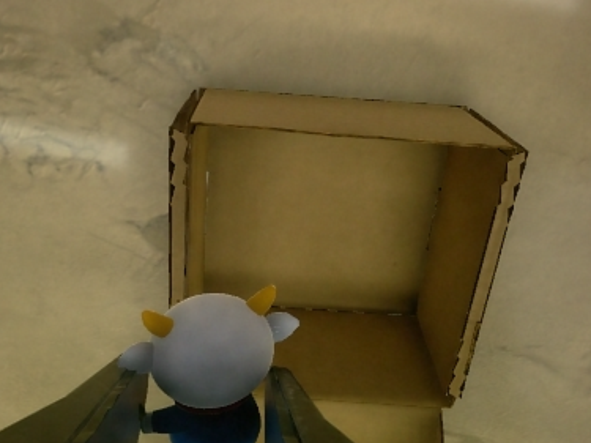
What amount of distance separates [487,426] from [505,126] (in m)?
0.164

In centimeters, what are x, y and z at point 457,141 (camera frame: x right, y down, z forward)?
(5.2, -2.6, 19.4)

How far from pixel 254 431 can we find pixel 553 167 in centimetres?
18.6

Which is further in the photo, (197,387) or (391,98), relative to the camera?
(391,98)

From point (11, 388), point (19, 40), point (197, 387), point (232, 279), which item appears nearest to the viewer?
point (197, 387)

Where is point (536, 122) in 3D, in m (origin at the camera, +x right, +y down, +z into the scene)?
(0.100, -0.041, 0.255)

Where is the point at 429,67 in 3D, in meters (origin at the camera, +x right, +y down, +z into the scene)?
(0.053, -0.062, 0.243)

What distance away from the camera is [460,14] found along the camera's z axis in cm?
23.6

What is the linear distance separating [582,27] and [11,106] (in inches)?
9.08

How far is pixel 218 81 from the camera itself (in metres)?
0.241

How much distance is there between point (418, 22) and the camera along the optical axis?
0.775 feet

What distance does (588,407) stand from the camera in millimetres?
318

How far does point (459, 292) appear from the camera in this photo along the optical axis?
0.226 meters

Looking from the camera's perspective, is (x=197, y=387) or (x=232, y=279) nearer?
(x=197, y=387)

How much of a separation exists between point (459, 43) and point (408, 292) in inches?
4.43

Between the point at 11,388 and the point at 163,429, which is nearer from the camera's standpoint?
the point at 163,429

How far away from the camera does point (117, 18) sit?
0.752ft

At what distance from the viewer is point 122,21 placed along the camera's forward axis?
230mm

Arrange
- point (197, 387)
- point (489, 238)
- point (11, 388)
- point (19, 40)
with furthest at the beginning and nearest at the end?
point (11, 388)
point (19, 40)
point (489, 238)
point (197, 387)

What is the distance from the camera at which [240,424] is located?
0.458ft

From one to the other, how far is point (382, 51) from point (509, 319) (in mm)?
145

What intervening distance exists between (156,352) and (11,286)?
180mm

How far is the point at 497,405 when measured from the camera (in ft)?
1.035
